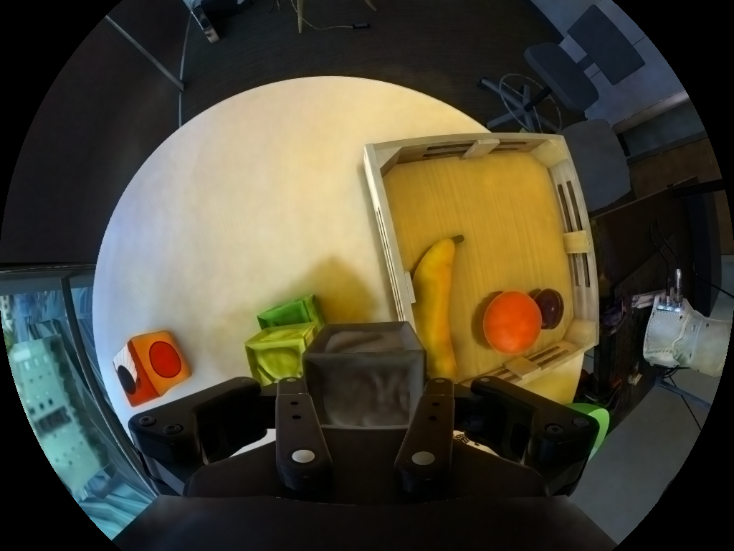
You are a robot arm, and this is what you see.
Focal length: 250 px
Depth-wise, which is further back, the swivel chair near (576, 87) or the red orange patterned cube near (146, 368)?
Out of the swivel chair near (576, 87) and the red orange patterned cube near (146, 368), the one further from the camera is the swivel chair.
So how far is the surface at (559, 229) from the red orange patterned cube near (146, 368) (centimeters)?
In the real scene, the surface at (559, 229) and the red orange patterned cube near (146, 368) are separated by 57.7 cm, point to point.
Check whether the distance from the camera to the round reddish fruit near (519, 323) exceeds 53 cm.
No.
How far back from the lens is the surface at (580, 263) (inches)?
The surface at (580, 263) is at a depth of 10.5 in.
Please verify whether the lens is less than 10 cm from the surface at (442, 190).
No.
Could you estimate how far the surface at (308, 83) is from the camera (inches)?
From where the picture was taken, the surface at (308, 83) is about 11.0 in away.
